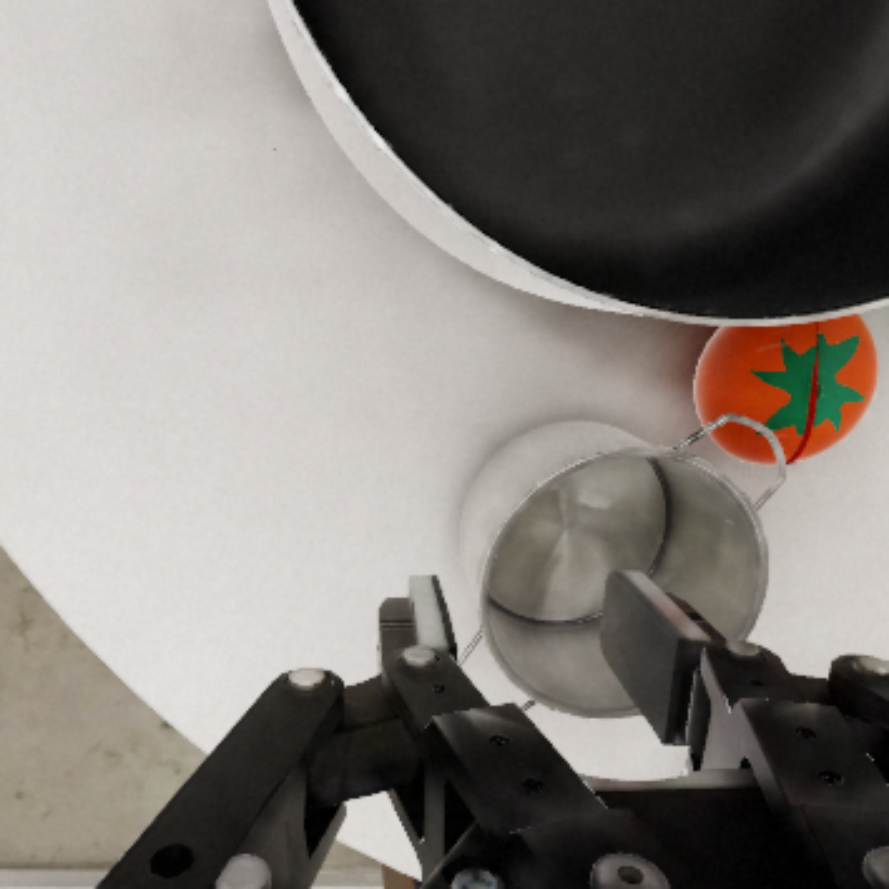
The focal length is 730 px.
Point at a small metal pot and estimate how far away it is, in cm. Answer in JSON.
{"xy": [593, 526], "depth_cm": 30.0}
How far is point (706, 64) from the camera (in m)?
0.247
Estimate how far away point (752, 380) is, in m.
0.245
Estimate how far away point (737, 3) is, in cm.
24.1
